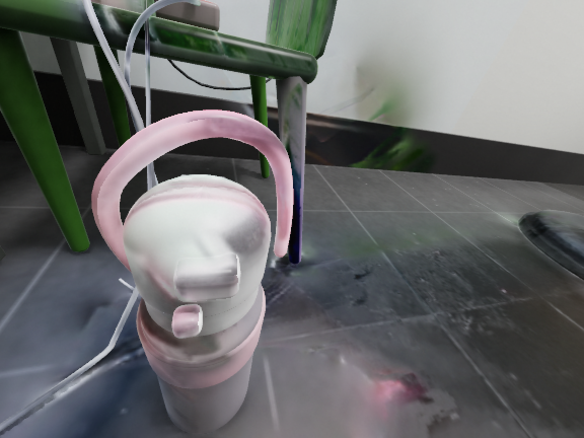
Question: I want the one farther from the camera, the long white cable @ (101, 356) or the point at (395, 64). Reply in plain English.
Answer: The point at (395, 64), I'd say.

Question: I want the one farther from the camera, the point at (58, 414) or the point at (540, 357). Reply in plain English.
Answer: The point at (540, 357), I'd say.

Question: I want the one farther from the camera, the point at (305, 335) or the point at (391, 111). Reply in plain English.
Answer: The point at (391, 111), I'd say.

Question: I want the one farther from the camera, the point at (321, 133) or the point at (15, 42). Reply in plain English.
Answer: The point at (321, 133), I'd say.

